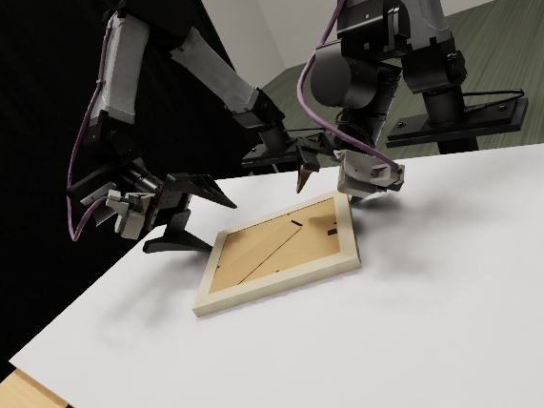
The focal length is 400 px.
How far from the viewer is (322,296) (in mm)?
495

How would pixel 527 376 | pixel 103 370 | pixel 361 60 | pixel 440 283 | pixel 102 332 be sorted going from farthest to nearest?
pixel 102 332, pixel 103 370, pixel 361 60, pixel 440 283, pixel 527 376

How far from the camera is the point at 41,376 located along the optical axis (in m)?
0.628

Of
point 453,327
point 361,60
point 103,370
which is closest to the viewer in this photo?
point 453,327

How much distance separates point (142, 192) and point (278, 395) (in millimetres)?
405

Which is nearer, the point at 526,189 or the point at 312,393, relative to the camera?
the point at 312,393

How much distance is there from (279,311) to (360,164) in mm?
210

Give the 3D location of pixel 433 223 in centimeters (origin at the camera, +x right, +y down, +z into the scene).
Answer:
(21.2, 2.6, 51.8)

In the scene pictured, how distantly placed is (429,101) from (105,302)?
0.678 metres

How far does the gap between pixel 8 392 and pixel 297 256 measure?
0.532 m

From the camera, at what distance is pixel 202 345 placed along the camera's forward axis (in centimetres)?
51.9

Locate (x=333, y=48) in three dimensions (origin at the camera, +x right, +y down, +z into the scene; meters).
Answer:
(0.069, -0.172, 0.444)

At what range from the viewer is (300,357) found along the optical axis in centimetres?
43.1

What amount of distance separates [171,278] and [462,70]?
593 millimetres

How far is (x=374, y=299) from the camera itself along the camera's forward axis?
17.79 inches

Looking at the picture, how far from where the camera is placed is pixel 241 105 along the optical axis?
0.863 m

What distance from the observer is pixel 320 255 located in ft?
1.772

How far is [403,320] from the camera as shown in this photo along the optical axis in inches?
16.14

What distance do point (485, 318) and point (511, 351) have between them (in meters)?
0.040

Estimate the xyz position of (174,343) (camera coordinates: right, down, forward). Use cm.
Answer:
(-13.2, 19.1, 54.8)

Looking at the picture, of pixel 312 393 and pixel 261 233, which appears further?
pixel 261 233

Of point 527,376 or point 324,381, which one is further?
point 324,381

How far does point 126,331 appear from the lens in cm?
62.7
